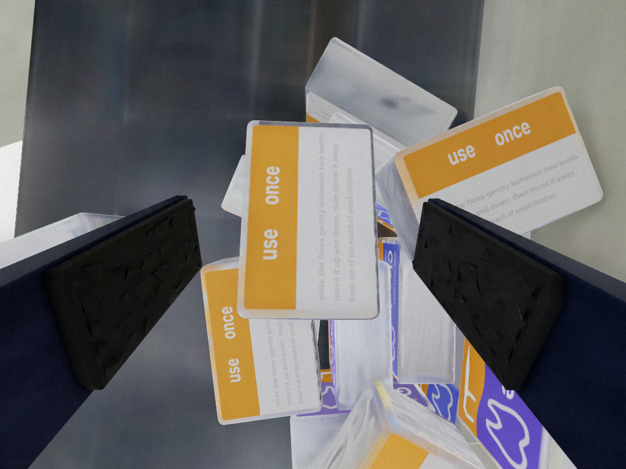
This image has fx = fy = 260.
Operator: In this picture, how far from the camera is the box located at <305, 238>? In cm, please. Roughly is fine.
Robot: Approximately 11 cm.
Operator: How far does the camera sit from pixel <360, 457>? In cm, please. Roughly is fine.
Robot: Approximately 12 cm.
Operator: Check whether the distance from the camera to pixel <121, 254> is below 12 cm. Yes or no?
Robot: Yes.
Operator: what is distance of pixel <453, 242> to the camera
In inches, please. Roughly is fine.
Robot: Approximately 3 in.
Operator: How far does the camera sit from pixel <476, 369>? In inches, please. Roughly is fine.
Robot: Approximately 5 in.
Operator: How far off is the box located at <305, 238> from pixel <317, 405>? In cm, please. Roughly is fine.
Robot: Approximately 10 cm.
